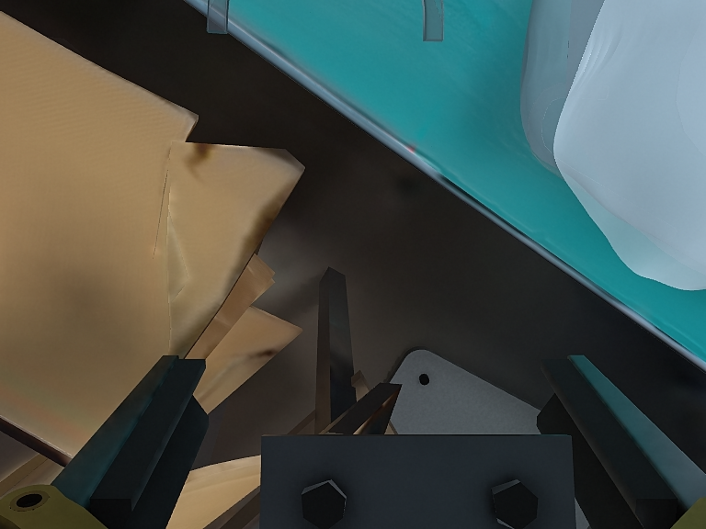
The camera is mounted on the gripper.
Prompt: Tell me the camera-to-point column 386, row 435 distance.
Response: I'd estimate 6.2 cm.

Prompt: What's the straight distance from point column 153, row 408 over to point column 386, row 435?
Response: Looks like 11.5 cm.

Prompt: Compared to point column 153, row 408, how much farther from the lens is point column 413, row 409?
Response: 99.0 cm.

